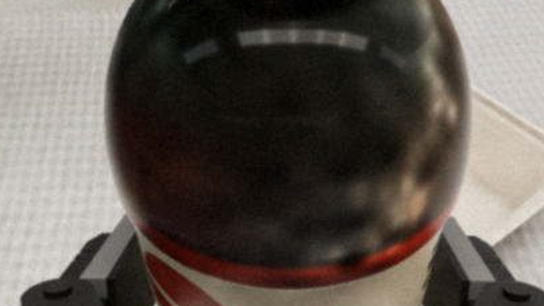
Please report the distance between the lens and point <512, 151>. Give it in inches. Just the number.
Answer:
14.5
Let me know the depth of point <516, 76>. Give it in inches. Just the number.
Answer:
18.5
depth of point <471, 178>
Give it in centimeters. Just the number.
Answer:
39.1
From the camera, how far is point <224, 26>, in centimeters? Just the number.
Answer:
8.4
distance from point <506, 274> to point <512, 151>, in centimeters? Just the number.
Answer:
26.2
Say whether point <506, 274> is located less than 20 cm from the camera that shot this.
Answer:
Yes.
